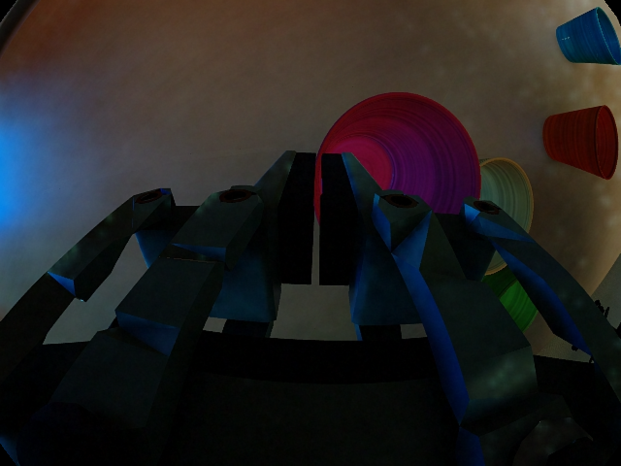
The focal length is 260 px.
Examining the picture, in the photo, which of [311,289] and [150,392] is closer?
[150,392]

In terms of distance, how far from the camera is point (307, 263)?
0.211ft

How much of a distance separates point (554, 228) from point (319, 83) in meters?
0.342

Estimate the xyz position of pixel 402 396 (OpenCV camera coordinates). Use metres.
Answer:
(0.008, 0.015, 0.019)

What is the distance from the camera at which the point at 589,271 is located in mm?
275

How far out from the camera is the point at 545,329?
298 mm

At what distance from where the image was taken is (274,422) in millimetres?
17

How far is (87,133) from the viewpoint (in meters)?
0.168

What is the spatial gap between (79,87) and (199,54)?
0.138m

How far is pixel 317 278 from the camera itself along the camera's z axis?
0.742ft

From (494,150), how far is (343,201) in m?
0.238

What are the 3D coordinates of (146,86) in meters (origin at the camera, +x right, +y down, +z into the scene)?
(-0.140, -0.124, 0.164)

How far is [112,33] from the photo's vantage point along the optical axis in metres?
0.140

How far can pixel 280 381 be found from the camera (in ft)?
0.069

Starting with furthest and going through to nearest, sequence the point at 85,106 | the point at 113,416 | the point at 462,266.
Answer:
the point at 85,106 > the point at 462,266 > the point at 113,416

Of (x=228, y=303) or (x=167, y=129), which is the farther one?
(x=167, y=129)

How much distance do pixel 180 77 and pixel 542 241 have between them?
0.436 metres
